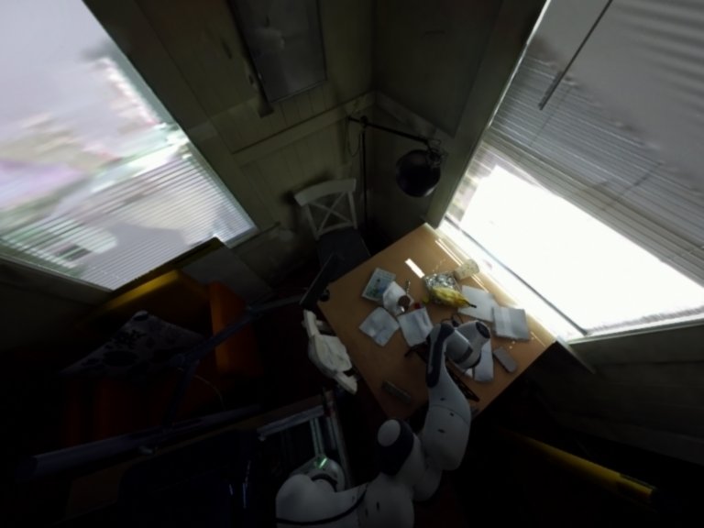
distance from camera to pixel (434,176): 35 in
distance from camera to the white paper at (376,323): 45 in
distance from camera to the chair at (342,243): 68 in
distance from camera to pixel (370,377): 41 in
